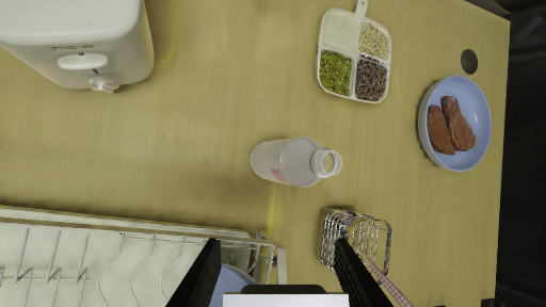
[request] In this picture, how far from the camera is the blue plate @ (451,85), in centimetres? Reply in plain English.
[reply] The distance between the lens and the blue plate @ (451,85) is 60.8 centimetres.
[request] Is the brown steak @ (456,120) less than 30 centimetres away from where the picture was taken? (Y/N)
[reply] N
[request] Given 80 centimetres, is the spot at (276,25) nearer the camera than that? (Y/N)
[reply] Y
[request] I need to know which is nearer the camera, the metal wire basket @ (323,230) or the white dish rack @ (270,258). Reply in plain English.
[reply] Between the white dish rack @ (270,258) and the metal wire basket @ (323,230), the nearer to the camera turns out to be the white dish rack.
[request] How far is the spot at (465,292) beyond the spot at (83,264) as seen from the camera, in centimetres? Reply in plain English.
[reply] From the viewpoint, the spot at (465,292) is farther than the spot at (83,264) by approximately 28.2 centimetres.
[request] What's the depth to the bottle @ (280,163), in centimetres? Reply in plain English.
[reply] The distance between the lens and the bottle @ (280,163) is 31.5 centimetres.
